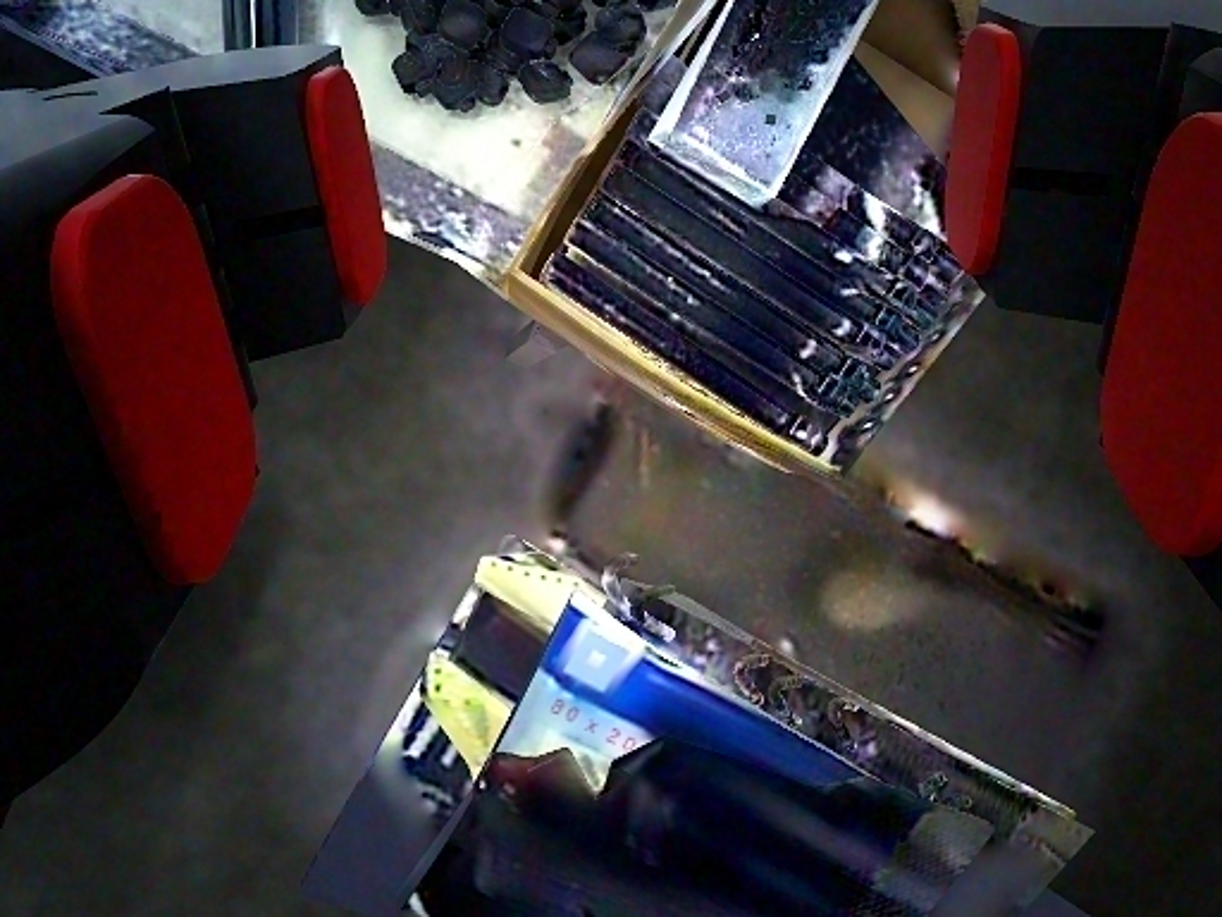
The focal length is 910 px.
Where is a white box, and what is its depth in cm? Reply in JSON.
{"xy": [755, 51], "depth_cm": 51.5}
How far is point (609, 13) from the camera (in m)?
0.58
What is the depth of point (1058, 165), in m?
0.12
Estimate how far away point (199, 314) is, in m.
0.09
